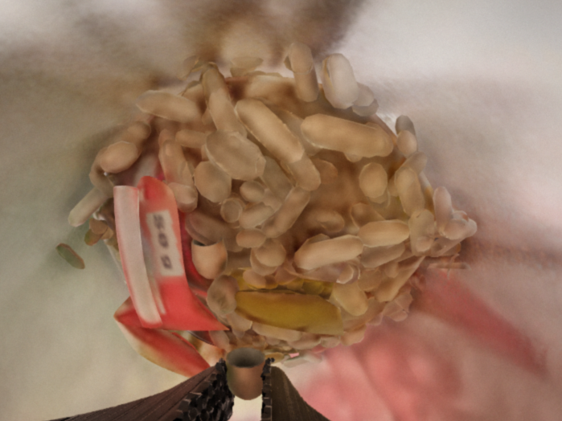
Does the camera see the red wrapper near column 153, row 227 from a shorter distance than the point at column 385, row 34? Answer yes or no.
No
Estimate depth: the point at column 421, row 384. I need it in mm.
100 mm
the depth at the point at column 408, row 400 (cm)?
10.0 cm
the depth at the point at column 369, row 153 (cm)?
8.1 cm
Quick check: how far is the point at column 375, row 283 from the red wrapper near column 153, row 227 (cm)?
10.0 cm
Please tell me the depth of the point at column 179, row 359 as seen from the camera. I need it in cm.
13.4 cm
